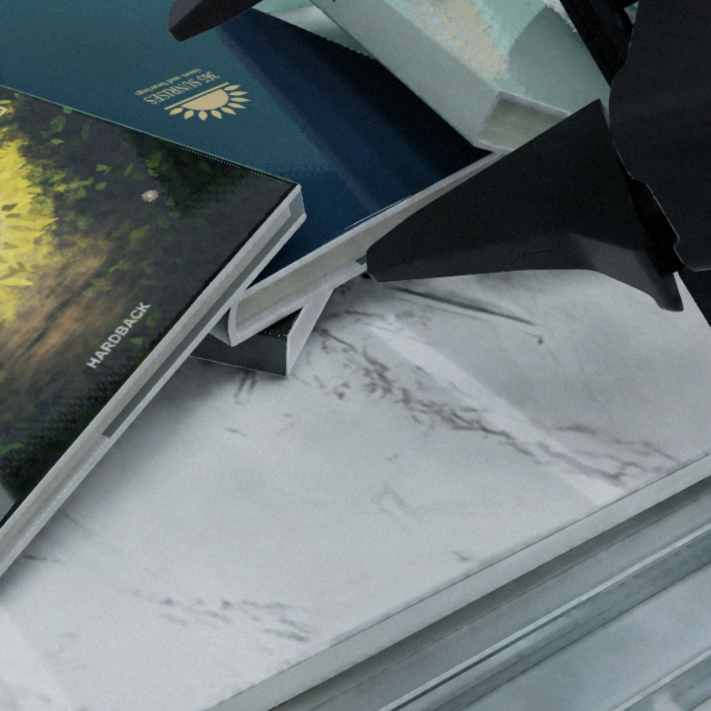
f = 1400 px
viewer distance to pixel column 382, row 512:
37.9 centimeters.
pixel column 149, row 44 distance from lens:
51.9 centimeters.
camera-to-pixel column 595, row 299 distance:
46.8 centimeters.
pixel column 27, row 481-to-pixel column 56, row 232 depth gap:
5.7 centimeters.
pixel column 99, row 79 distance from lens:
49.3 centimeters.
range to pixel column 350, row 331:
44.6 centimeters.
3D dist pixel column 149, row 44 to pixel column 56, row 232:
14.9 centimeters.
